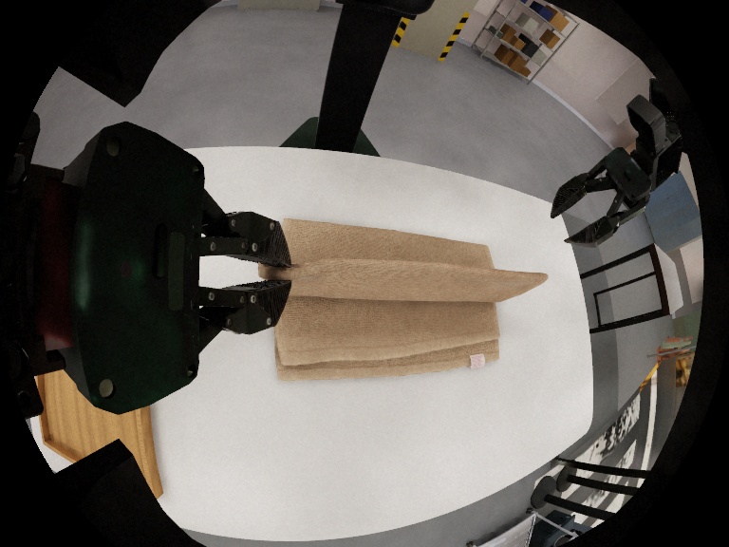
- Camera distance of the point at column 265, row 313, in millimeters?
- The depth is 150 mm.
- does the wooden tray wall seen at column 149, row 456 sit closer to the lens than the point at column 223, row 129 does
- yes
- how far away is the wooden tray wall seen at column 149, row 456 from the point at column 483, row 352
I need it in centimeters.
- Estimated: 48.8 cm.
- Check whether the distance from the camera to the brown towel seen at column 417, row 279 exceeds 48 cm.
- no
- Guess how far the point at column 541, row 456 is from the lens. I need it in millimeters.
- About 313 mm from the camera.
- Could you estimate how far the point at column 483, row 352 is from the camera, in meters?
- It's 0.342 m away.
